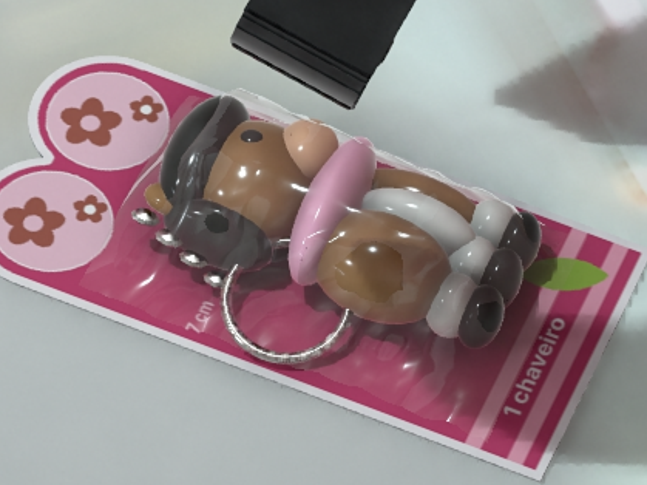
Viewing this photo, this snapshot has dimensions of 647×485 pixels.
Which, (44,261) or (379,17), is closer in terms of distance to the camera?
(379,17)

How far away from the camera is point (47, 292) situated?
121.2 cm

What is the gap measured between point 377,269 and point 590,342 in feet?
0.16

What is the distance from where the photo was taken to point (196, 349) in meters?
1.21

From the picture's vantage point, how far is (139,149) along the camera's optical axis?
123.4 centimetres

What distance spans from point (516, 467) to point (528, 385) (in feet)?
0.07

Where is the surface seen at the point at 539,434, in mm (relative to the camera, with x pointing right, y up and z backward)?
(43, -38, -1197)

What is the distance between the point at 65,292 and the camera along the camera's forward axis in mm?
1212

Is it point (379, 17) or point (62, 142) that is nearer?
point (379, 17)

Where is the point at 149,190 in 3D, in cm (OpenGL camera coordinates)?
(-3.5, 1.0, -121.0)

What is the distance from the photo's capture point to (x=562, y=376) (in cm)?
120.6

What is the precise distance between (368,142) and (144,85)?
5.6 centimetres

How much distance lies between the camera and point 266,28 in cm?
109.0

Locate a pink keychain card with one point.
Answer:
(454, 283)

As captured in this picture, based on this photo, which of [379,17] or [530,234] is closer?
[379,17]

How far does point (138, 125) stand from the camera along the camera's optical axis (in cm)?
123.8

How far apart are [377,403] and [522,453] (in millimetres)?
31

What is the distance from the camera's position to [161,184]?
1.21m
